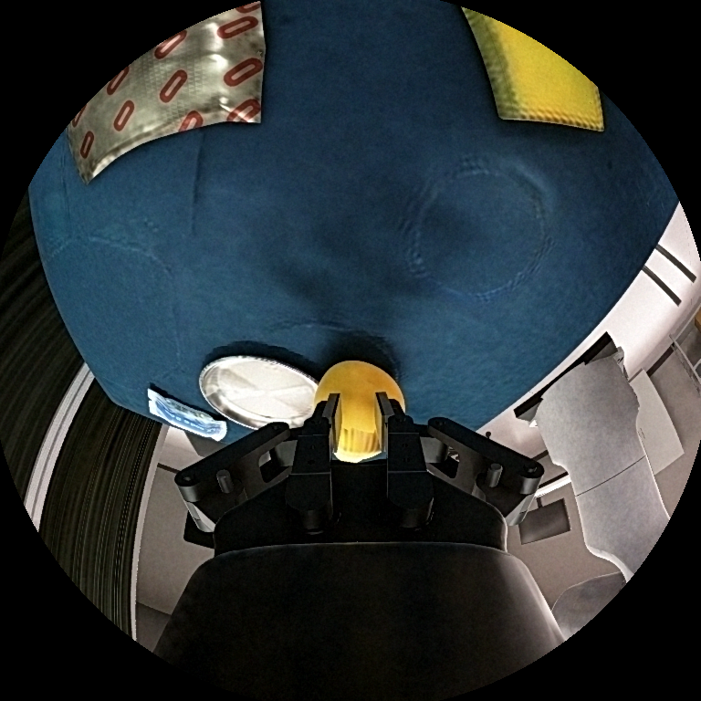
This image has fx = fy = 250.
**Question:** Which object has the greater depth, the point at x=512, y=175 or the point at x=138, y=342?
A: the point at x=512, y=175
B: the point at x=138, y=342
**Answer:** B

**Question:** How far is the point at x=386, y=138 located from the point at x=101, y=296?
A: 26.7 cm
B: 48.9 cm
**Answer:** A

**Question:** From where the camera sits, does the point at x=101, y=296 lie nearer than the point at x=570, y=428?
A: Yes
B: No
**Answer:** A

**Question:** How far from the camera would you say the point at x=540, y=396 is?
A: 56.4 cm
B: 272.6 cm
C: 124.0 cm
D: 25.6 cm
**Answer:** D

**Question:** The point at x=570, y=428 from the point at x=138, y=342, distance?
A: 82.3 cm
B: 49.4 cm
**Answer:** B

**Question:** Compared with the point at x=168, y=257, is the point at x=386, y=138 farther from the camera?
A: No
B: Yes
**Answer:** A

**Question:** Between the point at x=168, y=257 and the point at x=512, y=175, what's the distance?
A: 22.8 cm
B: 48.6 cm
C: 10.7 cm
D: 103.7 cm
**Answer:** A

